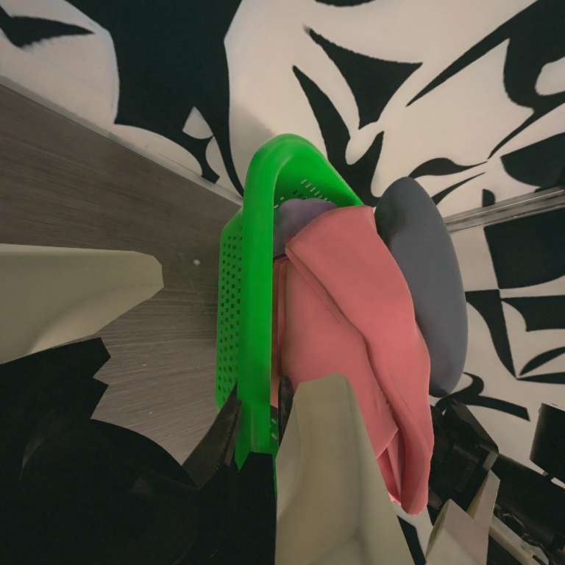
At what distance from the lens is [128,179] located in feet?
0.65

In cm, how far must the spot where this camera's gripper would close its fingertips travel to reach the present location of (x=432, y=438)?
14.3

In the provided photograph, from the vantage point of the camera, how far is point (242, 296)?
0.298 ft

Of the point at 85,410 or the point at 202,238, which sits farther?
the point at 202,238

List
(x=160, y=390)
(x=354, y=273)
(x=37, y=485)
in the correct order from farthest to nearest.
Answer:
(x=160, y=390), (x=354, y=273), (x=37, y=485)

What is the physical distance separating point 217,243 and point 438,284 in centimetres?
25.9

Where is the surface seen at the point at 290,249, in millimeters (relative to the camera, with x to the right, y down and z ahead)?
(4, -18, 99)

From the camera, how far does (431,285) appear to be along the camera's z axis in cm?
17.2

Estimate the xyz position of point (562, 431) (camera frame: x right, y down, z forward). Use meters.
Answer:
(0.250, 0.133, 0.166)

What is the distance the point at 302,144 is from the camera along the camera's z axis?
124mm

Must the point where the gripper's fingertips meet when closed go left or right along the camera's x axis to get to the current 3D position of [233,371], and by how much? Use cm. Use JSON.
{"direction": "left", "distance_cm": 2.4}

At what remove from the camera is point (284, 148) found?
0.357ft

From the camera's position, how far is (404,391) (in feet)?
0.44

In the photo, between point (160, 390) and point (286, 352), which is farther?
point (160, 390)

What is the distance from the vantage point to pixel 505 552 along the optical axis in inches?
4.53

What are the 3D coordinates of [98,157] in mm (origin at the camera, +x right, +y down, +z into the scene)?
(-182, -124, 184)

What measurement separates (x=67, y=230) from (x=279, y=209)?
188mm

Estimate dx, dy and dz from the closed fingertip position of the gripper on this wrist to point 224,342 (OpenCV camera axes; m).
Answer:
(-0.037, -0.009, 0.045)

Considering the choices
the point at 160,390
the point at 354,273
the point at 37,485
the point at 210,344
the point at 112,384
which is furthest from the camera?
the point at 210,344

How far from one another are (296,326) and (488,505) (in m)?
0.20

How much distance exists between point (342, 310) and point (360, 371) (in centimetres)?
4.4

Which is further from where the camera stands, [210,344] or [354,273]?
[210,344]

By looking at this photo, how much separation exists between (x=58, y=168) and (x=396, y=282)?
0.29 meters

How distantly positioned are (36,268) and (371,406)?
0.504 feet

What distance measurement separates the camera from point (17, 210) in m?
0.14

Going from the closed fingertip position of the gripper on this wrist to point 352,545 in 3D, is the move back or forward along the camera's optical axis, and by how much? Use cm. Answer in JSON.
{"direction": "back", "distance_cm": 9.0}

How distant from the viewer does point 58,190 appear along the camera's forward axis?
0.16 meters
